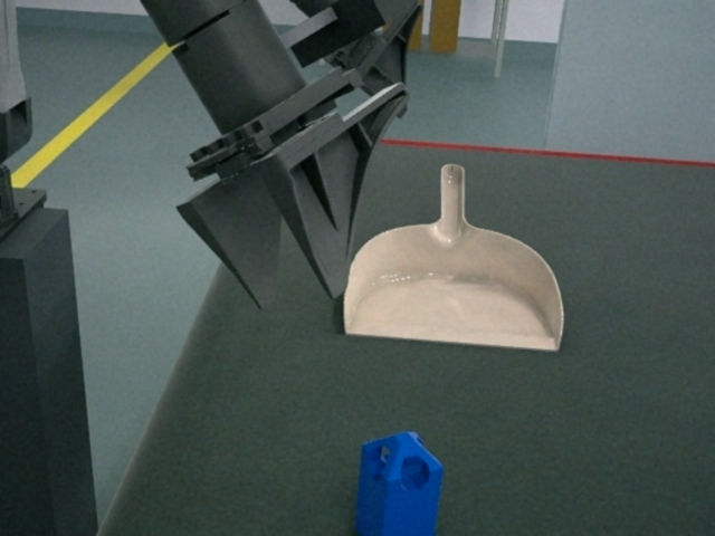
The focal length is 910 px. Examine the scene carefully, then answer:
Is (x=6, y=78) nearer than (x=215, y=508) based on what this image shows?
No

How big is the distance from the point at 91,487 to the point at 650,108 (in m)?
1.086

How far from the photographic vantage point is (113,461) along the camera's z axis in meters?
1.980

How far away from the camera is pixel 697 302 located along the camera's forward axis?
3.505 ft

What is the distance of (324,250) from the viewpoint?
1.590ft

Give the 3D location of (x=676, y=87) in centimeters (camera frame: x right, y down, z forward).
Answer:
(53.8, -30.4, 153.8)

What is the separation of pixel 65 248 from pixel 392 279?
0.399 meters

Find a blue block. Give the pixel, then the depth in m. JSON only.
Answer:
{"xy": [409, 479], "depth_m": 0.654}

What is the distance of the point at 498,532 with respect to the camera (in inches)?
27.66

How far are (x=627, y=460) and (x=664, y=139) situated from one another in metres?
0.928

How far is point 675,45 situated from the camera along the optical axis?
1.507 m

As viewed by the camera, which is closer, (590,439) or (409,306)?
(590,439)

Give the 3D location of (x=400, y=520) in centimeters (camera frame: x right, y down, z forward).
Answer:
(3.1, 18.1, 65.0)

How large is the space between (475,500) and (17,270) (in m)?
0.560

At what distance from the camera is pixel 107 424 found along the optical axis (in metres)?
2.096

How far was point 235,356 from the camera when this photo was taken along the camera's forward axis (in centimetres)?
92.0

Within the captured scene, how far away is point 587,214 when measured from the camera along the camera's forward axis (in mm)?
1292

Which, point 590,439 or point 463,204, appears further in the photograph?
point 463,204

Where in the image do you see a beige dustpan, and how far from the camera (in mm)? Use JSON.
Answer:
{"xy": [420, 284], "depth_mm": 1068}
